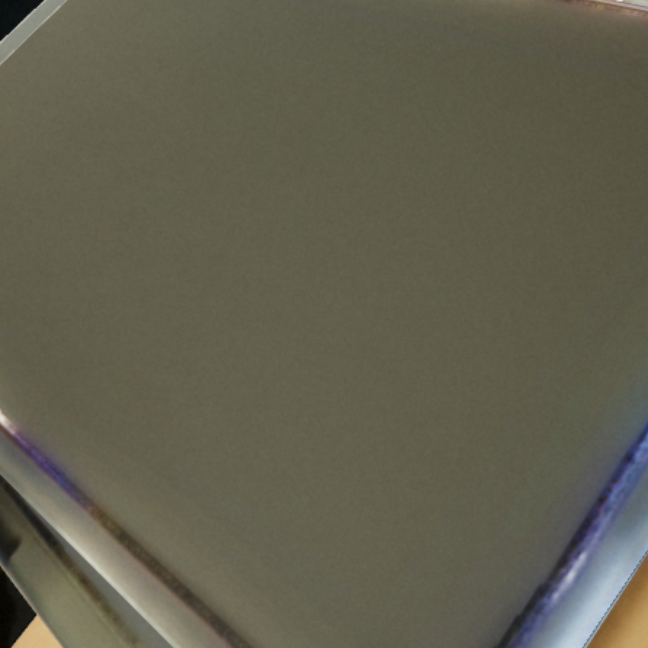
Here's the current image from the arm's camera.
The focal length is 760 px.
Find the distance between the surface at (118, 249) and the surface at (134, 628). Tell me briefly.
Looks like 13.4 centimeters.

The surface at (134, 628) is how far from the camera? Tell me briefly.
It's about 23.6 centimeters away.

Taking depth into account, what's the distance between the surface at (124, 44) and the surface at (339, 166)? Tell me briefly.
Around 14.5 centimeters, point to point.

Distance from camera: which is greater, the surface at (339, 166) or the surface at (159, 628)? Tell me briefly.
It would be the surface at (339, 166).

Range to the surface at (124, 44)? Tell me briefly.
35.2 centimeters, roughly.

